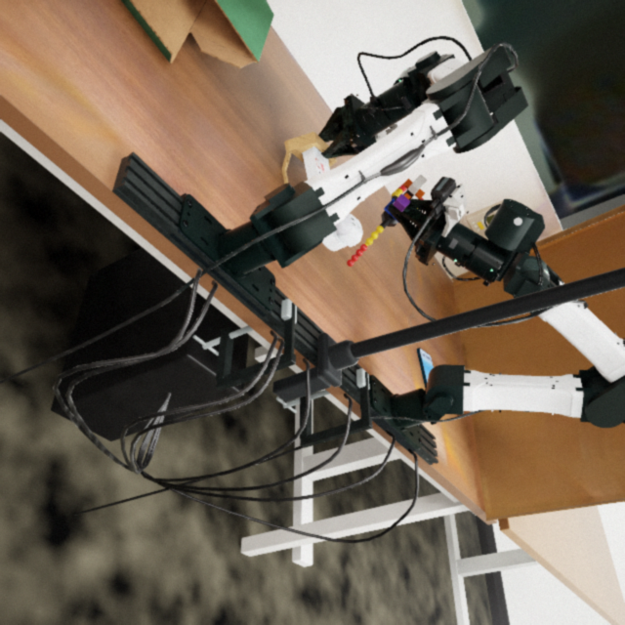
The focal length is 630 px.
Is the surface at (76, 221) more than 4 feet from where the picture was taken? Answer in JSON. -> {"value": true}
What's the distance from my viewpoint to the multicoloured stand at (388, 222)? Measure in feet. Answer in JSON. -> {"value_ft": 3.6}
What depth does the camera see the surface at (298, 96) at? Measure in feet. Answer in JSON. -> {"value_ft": 4.6}
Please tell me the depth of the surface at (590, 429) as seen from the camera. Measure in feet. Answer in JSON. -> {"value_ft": 5.0}
